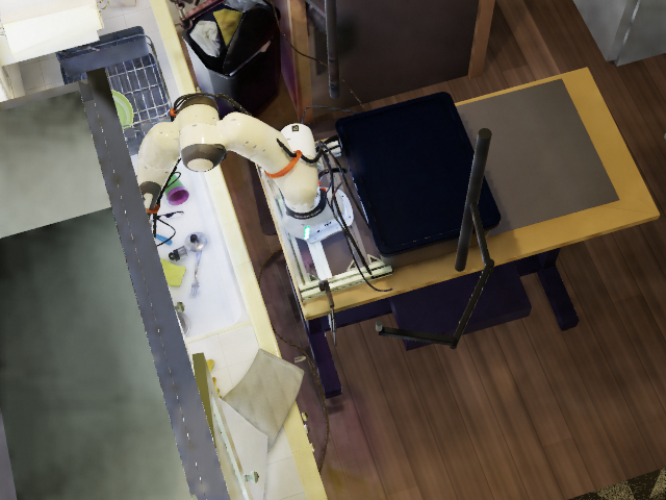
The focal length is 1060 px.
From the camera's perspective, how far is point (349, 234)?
3.258 metres

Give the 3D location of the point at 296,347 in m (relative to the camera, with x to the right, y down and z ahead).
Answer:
(-0.147, 0.386, 4.215)

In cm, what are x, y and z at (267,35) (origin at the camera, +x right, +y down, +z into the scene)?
(-26.0, -85.5, 424.3)

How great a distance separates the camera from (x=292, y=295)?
170.23 inches

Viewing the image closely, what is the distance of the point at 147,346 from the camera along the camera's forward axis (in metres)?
2.006

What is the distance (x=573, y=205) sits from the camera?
342.2cm

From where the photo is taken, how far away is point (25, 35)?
3.011 m

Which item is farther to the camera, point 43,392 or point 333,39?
point 333,39

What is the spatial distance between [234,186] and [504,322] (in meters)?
1.300

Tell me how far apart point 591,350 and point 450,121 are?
4.317 feet

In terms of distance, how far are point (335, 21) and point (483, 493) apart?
1828 mm

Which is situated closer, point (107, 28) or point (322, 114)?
point (107, 28)

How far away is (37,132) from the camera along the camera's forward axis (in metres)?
1.867

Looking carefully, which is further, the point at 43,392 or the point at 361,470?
the point at 361,470

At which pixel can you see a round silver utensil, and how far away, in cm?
(199, 242), 358.7 cm

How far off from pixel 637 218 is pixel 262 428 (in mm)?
1366

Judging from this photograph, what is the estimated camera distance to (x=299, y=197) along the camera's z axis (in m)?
3.006

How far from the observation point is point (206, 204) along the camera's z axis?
3.514 metres

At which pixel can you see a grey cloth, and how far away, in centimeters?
[270, 378], 316.0 centimeters
